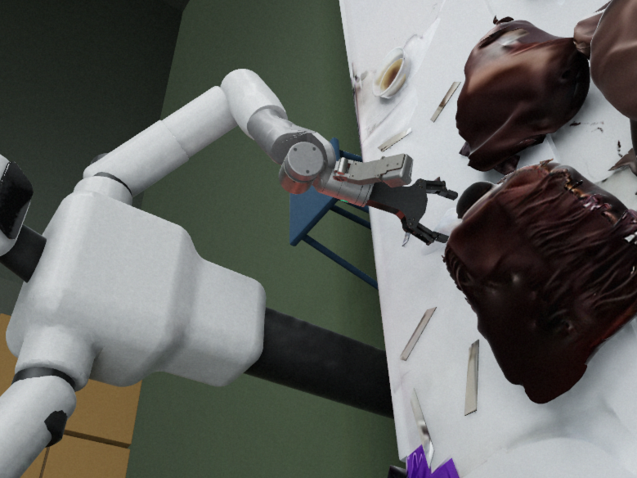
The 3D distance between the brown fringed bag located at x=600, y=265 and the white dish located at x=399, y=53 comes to 94.1 cm.
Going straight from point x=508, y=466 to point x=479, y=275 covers 25.3 cm.
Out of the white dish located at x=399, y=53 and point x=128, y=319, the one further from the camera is the white dish located at x=399, y=53.
